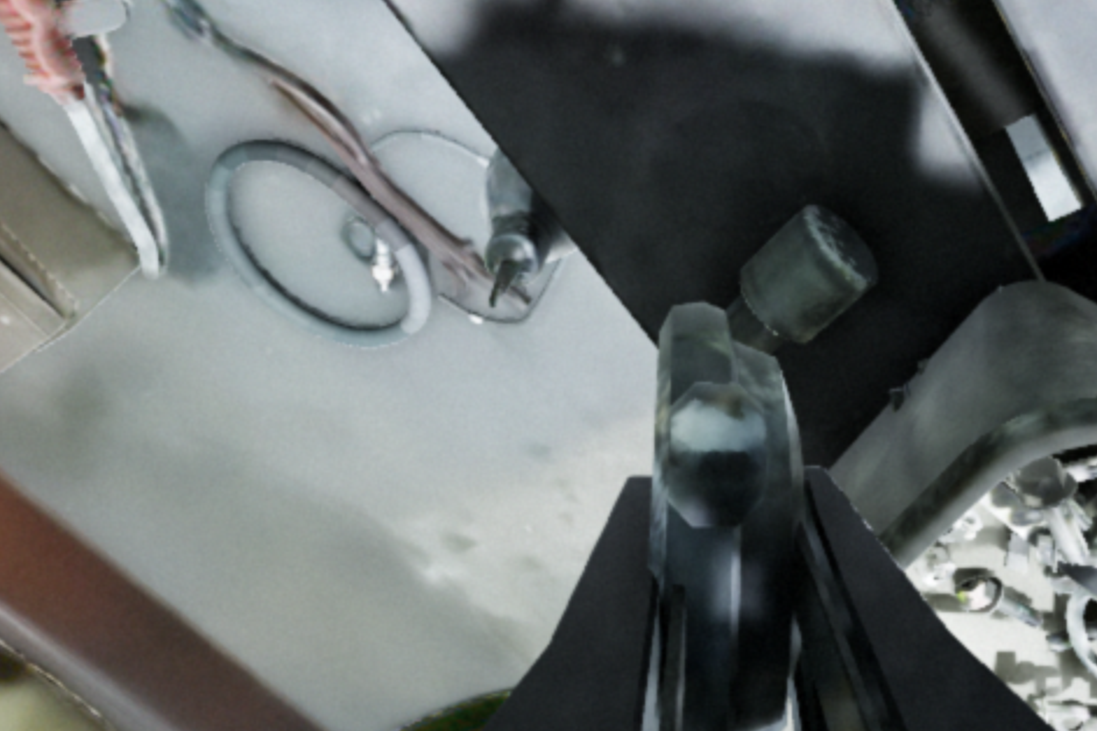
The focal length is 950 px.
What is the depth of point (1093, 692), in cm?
24.8
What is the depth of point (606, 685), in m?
0.07
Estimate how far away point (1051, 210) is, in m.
0.54
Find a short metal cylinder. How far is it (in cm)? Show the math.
Location: (823, 275)
Endpoints: (759, 251), (828, 320)
Size in the image = sqrt((828 - 759)**2 + (320 - 251)**2) = 98 px
True size ~ 1.8 cm
Distance = focal length * true size / size in the image = 950 * 1.8 / 98 = 17.4 cm
